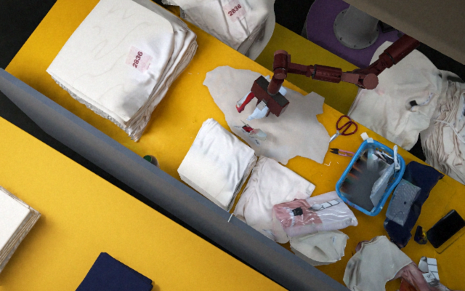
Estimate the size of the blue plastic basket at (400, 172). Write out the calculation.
Physical size ≈ 30.2 cm
Edge pixels: (355, 208), (386, 145)
Size in the image = √((386 − 355)² + (208 − 145)²) = 70 px
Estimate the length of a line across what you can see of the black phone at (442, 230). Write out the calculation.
Physical size ≈ 17.6 cm
Edge pixels: (429, 241), (460, 216)
Size in the image = √((460 − 429)² + (241 − 216)²) = 40 px
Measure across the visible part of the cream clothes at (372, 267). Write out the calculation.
Physical size ≈ 15.9 cm
Edge pixels: (356, 252), (387, 280)
Size in the image = √((387 − 356)² + (280 − 252)²) = 42 px
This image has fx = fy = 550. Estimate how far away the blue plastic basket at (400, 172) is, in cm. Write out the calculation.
Depth = focal length × physical size / size in the image = 550 × 30.2 / 70 = 237.3 cm
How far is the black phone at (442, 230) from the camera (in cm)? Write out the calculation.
Depth = focal length × physical size / size in the image = 550 × 17.6 / 40 = 242.0 cm
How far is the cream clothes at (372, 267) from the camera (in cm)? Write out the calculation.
Depth = focal length × physical size / size in the image = 550 × 15.9 / 42 = 208.2 cm
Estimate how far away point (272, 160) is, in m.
2.359
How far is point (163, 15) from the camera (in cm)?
242.1
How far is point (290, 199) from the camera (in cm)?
231.7
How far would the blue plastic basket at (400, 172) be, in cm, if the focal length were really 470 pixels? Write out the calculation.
Depth = focal length × physical size / size in the image = 470 × 30.2 / 70 = 202.8 cm
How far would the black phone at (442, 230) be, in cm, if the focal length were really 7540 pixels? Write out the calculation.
Depth = focal length × physical size / size in the image = 7540 × 17.6 / 40 = 3317.6 cm
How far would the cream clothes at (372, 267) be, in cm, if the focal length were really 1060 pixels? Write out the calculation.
Depth = focal length × physical size / size in the image = 1060 × 15.9 / 42 = 401.3 cm
